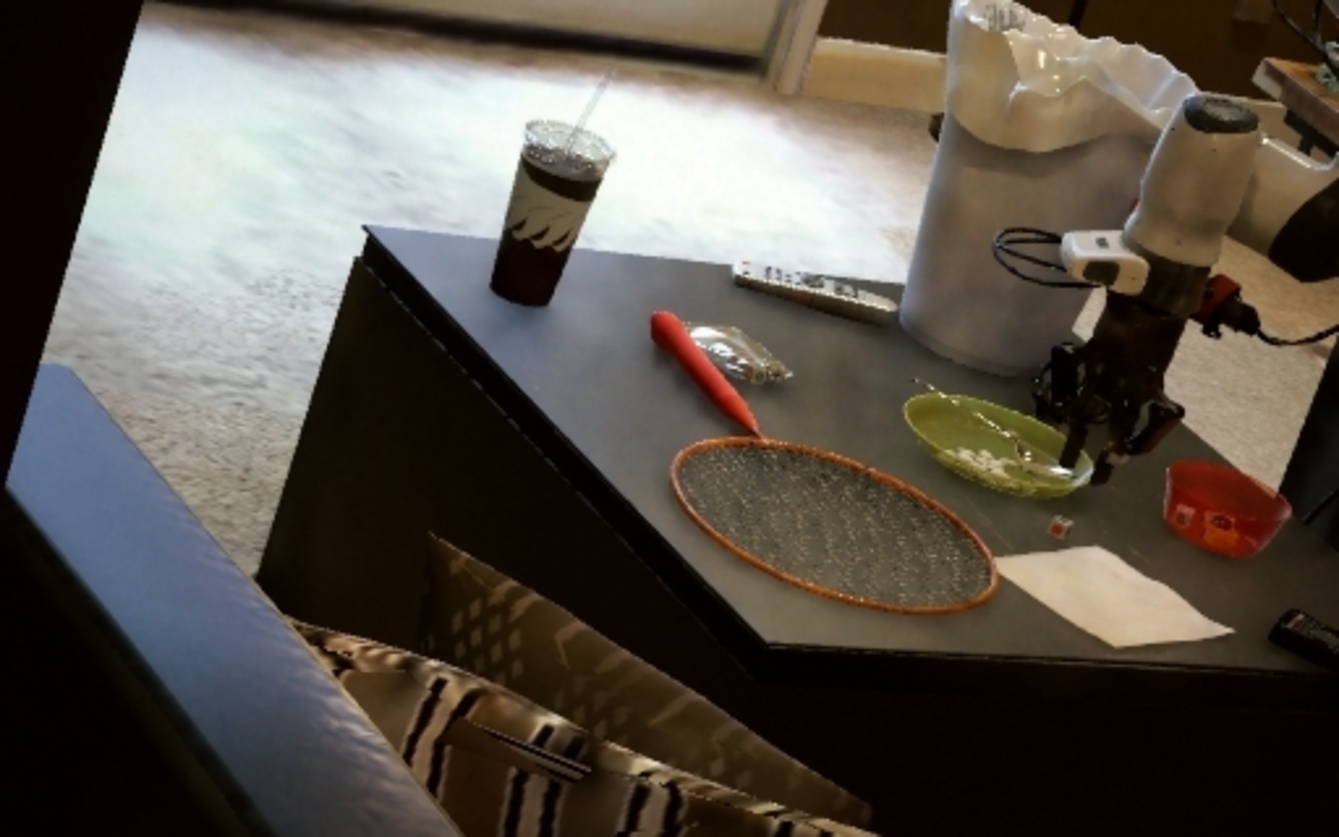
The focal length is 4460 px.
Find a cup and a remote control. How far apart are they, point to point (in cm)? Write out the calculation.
Cup: at (547, 189), depth ≈ 406.4 cm
Remote control: at (851, 304), depth ≈ 435.1 cm
Gap across the image ≈ 30.4 cm
Depth gap = 435.1 − 406.4 = 28.7 cm
Distance = √(gap across the image² + depth gap²) = √(30.4² + 28.7²) = 41.8 cm
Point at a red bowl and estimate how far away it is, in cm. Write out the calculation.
Location: (1209, 506)
Edges: (1166, 491), (1278, 528)
Size in the image = √((1278 − 1166)² + (528 − 491)²) = 118 px
Physical size ≈ 10.7 cm
Depth = focal length × physical size ÷ size in the image = 4460 × 10.7 ÷ 118 = 404.4 cm
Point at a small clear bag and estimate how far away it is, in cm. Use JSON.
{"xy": [728, 349], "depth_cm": 412.4}
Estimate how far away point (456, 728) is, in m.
2.60
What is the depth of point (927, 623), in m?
3.72
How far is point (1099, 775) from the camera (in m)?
3.82
